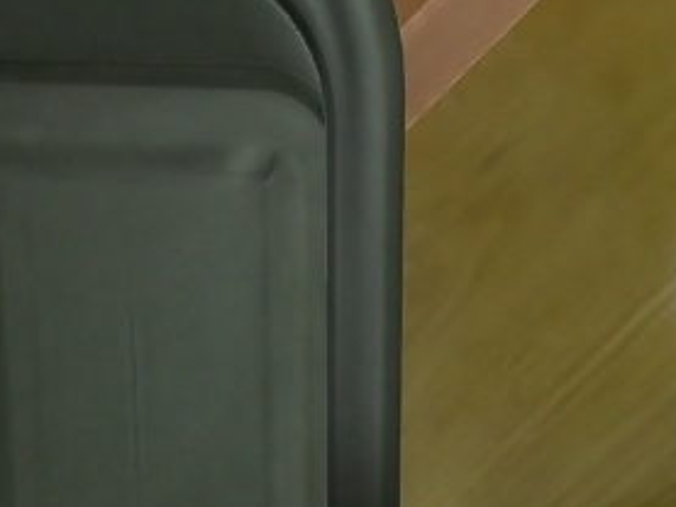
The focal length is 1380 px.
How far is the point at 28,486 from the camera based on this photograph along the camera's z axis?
9.89 inches

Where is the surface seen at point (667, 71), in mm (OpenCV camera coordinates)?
(99, -54, 422)

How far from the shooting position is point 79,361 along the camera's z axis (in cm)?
24.2

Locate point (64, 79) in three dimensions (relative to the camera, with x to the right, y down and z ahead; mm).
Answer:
(-46, -29, 234)

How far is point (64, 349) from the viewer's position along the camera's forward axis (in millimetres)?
243

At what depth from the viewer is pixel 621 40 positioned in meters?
0.424

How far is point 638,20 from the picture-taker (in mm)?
422

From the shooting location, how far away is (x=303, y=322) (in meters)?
0.227

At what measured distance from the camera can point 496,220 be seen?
445mm

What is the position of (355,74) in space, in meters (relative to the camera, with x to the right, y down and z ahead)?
(0.002, -0.020, 0.157)

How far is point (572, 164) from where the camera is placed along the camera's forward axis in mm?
435

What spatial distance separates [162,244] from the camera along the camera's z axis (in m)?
0.232
